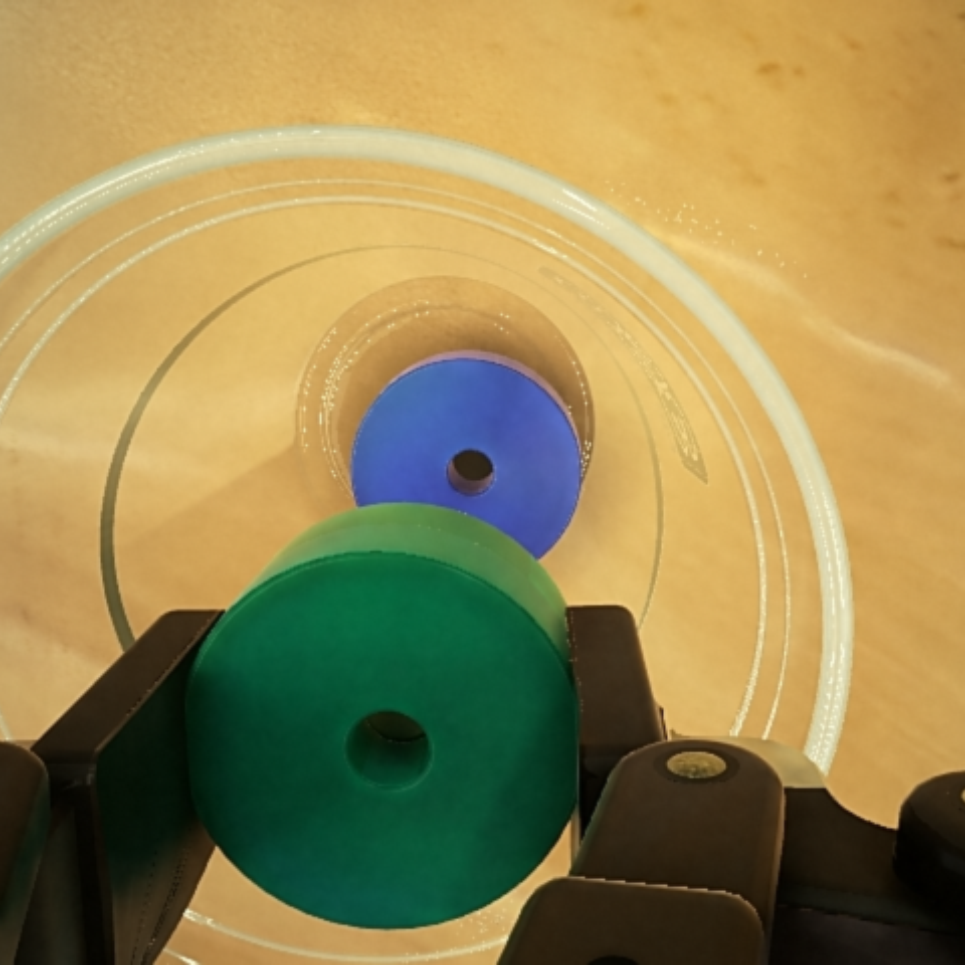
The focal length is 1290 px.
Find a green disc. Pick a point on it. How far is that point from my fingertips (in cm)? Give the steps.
Where the fingertips would meet: at (405, 693), depth ≈ 13.5 cm
Green disc: at (306, 797), depth ≈ 11.7 cm
Ahead = object depth - fingertip depth = 11.7 - 13.5 = -1.8 cm
Right of the fingertips ≈ -0.7 cm
Down from the fingertips ≈ 0.7 cm
Total distance = √(ahead² + right² + down²) = √((-1.8)² + (-0.7)² + 0.7²) = 2.1 cm
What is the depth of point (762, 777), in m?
0.086
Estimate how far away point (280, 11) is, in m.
0.208
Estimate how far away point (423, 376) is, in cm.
20.2
